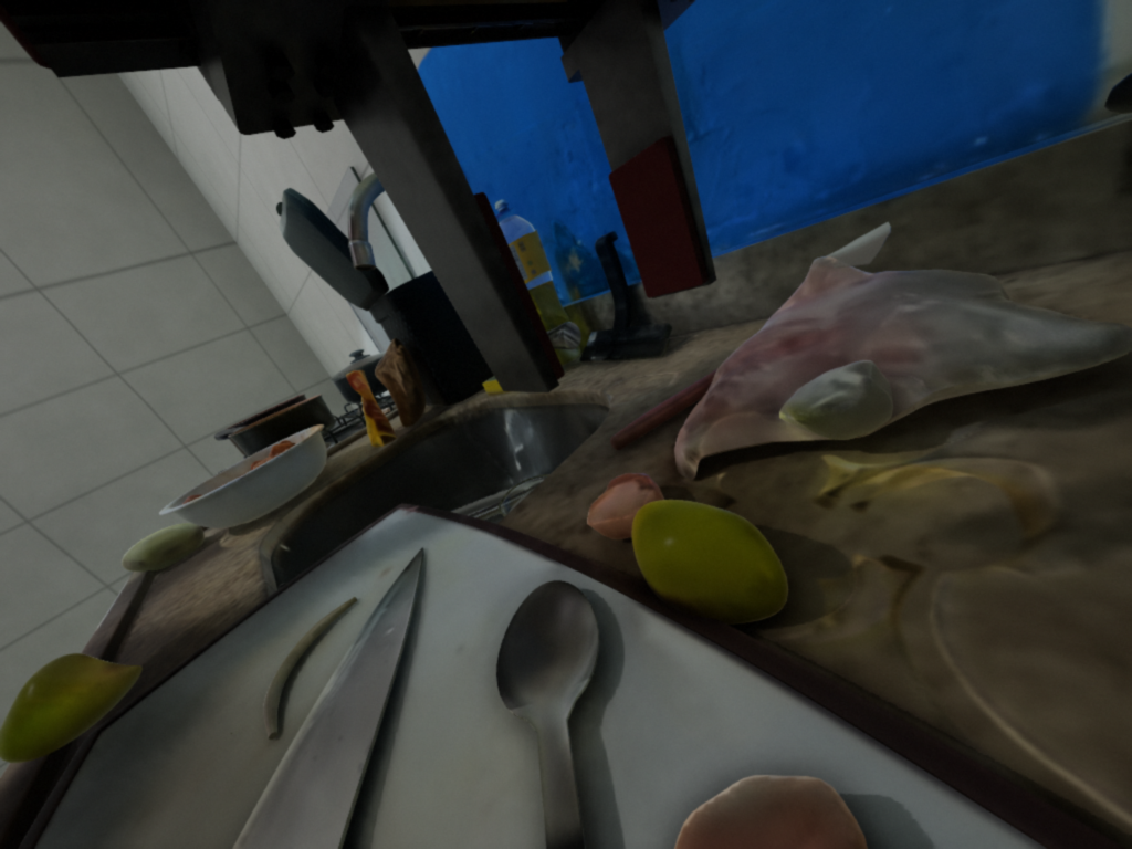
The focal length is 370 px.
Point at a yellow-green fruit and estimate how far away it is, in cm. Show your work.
Position in the image: (737, 579)
Endpoints: (695, 615), (723, 509)
Size in the image = sqrt((723 - 695)^2 + (615 - 509)^2) = 110 px
Physical size ≈ 3.7 cm
Distance from the camera = focal length * physical size / size in the image = 370 * 3.7 / 110 = 12.4 cm
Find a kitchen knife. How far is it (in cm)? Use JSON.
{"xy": [287, 806], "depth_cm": 12.4}
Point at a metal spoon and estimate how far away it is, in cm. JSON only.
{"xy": [566, 648], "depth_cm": 13.6}
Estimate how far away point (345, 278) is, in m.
0.573
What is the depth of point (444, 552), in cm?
22.9
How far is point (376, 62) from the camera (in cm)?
6.1
